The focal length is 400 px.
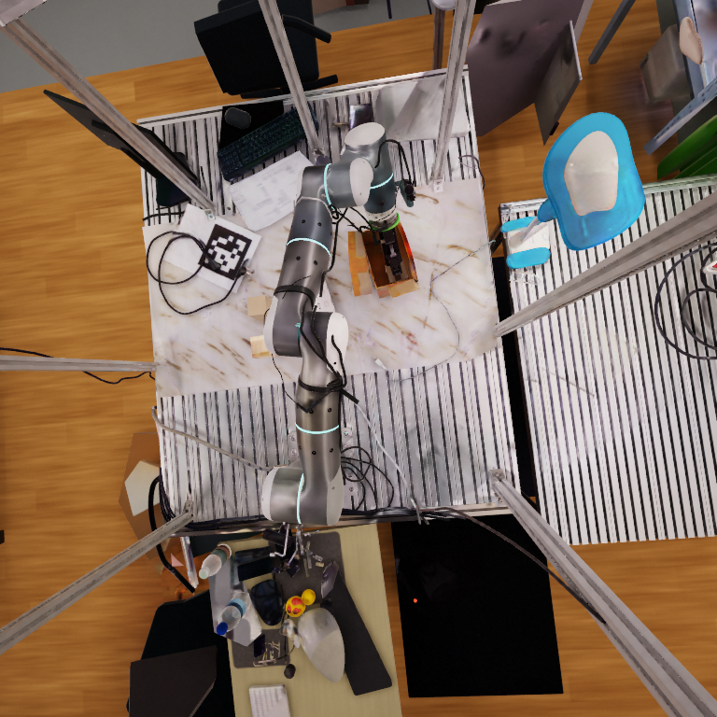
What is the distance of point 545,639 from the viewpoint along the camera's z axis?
53.25 inches

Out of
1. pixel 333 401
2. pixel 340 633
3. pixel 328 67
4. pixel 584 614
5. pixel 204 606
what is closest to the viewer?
pixel 333 401

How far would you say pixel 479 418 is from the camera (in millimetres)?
1309

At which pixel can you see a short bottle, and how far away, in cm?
[209, 564], 125.1 cm

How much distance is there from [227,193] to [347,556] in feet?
4.360

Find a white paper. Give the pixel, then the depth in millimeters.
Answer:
[242,248], 1405 millimeters

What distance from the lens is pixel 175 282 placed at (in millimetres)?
1427

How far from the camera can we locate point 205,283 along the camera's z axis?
55.71 inches

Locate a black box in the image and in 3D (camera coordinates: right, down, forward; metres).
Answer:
[245, 572], at (-0.377, 0.713, 1.331)

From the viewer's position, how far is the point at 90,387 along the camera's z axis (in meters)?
2.243

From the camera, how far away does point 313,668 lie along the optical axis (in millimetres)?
1336

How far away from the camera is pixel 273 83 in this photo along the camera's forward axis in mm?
1796

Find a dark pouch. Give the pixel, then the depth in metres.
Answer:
[266, 599], 1.343 metres

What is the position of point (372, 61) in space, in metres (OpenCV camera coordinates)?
(0.074, -1.622, 2.183)

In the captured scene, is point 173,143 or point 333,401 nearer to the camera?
point 333,401

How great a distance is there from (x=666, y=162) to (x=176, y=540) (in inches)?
121.00

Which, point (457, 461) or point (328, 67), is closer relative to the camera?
point (457, 461)

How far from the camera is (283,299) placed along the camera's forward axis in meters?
0.823

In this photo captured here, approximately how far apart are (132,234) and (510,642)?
103.04 inches

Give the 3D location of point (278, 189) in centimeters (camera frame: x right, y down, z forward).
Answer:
(-28.0, -59.1, 140.3)

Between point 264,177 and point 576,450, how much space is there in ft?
4.638

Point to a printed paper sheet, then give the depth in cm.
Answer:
(267, 188), 140.8 cm
